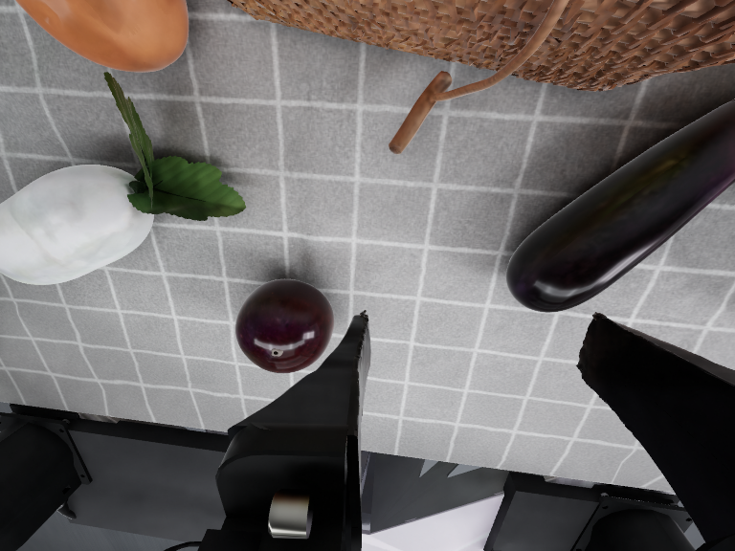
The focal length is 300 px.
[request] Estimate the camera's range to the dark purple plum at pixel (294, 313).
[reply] 0.17 m or so.
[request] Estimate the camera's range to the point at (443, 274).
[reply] 0.20 m or so.
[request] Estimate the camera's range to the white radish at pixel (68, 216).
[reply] 0.16 m or so.
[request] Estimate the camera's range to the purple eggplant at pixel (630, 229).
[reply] 0.14 m or so.
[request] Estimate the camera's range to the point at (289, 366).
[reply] 0.18 m or so.
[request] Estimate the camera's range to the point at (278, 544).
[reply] 0.05 m or so.
